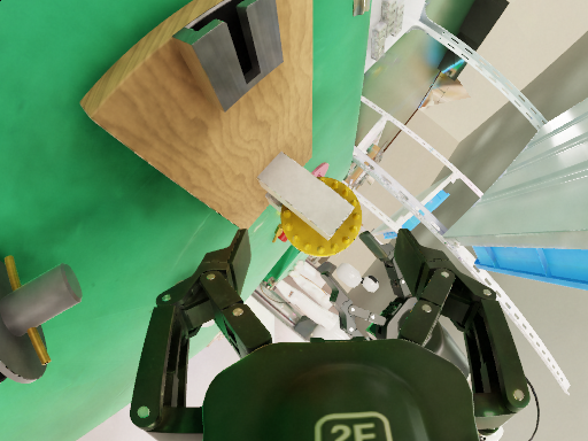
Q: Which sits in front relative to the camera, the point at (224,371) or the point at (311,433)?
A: point at (311,433)
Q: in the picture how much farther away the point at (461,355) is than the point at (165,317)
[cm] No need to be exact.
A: 17
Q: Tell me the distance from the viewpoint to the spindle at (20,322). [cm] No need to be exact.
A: 4
